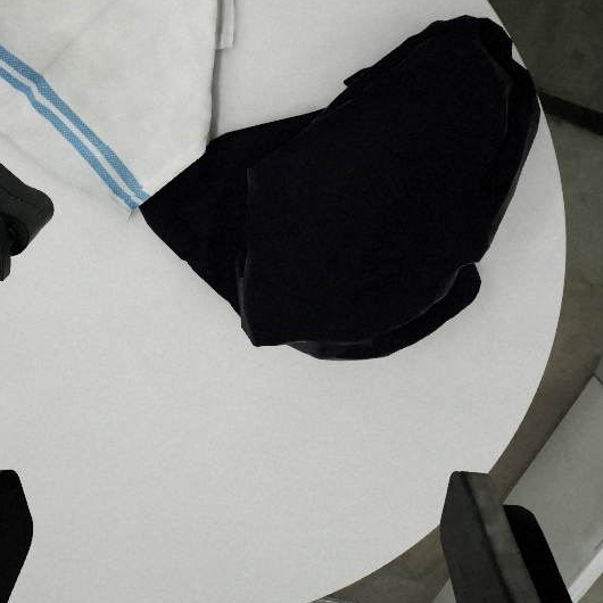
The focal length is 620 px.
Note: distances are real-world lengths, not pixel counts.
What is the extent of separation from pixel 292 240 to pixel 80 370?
287 millimetres

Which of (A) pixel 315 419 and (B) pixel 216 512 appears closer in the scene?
(A) pixel 315 419

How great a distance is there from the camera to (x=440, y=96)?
0.451 metres

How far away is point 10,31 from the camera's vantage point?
0.445 m

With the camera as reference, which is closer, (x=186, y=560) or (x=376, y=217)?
(x=376, y=217)

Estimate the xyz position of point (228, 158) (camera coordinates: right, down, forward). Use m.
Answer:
(-0.064, -0.124, 0.535)

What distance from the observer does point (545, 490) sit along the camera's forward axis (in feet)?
5.211

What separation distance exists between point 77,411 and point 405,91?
459mm

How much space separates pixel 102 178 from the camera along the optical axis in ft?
1.698

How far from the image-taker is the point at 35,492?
69.6 centimetres

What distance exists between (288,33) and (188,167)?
0.456ft

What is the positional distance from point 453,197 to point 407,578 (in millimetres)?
1632

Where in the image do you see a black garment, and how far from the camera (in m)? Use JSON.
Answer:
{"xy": [435, 156], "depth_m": 0.478}

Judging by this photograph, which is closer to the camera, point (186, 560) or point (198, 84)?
point (198, 84)

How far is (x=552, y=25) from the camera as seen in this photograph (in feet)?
3.870

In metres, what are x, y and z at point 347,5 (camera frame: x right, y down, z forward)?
(0.037, -0.240, 0.498)

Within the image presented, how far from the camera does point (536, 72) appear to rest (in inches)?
47.89

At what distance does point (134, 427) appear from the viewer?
0.666 m
